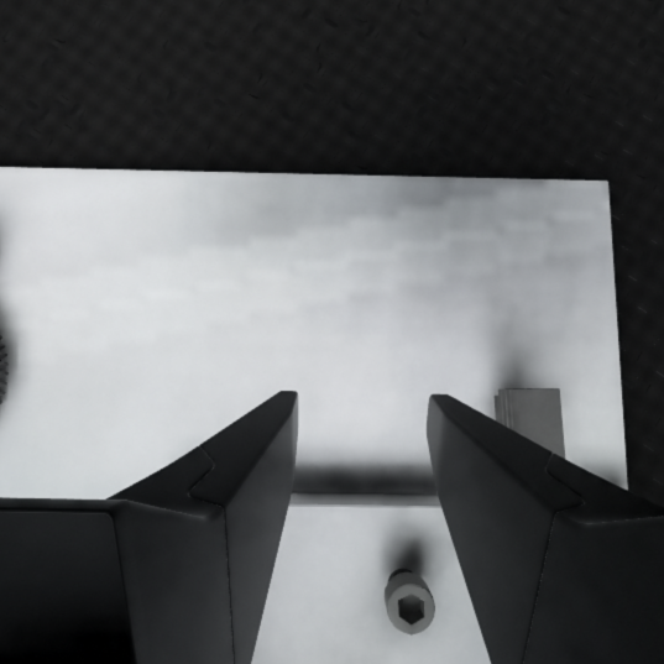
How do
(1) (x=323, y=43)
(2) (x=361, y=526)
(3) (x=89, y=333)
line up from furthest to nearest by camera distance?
(1) (x=323, y=43)
(3) (x=89, y=333)
(2) (x=361, y=526)

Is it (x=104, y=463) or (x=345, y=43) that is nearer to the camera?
(x=104, y=463)

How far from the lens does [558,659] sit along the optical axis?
0.183ft

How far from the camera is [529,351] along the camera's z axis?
0.160 metres

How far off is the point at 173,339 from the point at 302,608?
0.094 m

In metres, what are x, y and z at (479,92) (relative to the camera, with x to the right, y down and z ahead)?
(0.058, -0.094, 0.180)

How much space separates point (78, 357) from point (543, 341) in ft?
0.525

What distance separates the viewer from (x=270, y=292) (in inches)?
6.41

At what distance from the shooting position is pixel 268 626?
0.451ft

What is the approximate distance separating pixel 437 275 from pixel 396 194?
0.033 metres

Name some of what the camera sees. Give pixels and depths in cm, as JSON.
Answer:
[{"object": "small grey bolt", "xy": [411, 591], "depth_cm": 12.4}]

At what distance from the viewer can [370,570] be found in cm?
13.9

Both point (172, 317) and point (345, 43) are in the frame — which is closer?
point (172, 317)

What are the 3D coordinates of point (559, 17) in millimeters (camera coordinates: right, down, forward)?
(91, -126, 183)

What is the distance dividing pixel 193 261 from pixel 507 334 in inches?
4.44

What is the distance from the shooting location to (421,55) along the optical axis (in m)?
0.182

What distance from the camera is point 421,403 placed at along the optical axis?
6.24 inches

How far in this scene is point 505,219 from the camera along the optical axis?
0.545ft
